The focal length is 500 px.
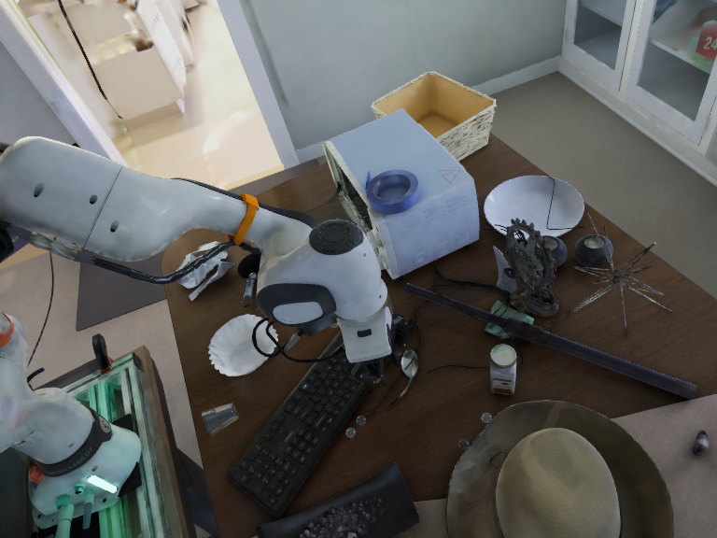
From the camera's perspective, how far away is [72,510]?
915mm

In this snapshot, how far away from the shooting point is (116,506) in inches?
37.02

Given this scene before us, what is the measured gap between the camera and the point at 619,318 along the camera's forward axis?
3.160ft

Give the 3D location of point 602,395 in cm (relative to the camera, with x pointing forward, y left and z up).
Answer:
(87.4, -43.0, -22.3)

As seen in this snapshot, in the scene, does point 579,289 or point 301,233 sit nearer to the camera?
point 301,233

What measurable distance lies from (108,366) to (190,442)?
0.801m

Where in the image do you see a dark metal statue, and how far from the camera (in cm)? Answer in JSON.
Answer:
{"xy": [541, 295], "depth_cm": 95.7}

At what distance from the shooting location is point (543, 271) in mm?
1076

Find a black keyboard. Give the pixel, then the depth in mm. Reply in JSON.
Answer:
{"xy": [298, 420], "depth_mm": 955}

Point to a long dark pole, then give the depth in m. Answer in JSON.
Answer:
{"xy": [535, 333], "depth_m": 0.932}

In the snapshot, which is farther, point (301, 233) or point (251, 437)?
point (251, 437)

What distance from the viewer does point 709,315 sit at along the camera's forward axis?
928mm

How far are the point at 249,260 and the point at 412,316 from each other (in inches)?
17.82

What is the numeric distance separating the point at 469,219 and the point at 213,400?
66.8 cm

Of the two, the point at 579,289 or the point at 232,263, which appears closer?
the point at 579,289

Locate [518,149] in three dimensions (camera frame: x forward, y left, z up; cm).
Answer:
(254.5, -82.1, 61.0)

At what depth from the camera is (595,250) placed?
39.89 inches

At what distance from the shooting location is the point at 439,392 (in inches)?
37.23

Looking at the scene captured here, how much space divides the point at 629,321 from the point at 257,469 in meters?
0.757

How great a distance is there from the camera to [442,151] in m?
1.100
